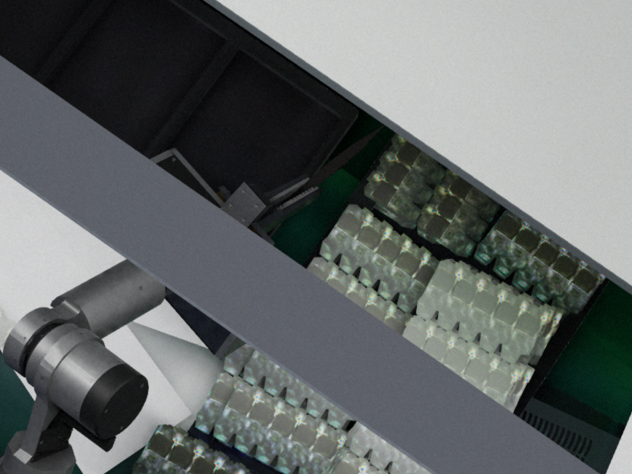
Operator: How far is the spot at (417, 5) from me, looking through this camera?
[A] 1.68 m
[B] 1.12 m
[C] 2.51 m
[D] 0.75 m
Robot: [B] 1.12 m
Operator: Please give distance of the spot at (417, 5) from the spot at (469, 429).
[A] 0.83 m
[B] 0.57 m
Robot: [B] 0.57 m
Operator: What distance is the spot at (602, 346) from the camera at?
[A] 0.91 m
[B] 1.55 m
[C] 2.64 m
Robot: [B] 1.55 m
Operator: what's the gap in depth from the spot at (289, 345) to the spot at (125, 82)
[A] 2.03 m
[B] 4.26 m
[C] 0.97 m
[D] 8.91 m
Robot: [C] 0.97 m
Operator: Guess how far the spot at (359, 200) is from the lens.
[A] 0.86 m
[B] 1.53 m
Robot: [B] 1.53 m
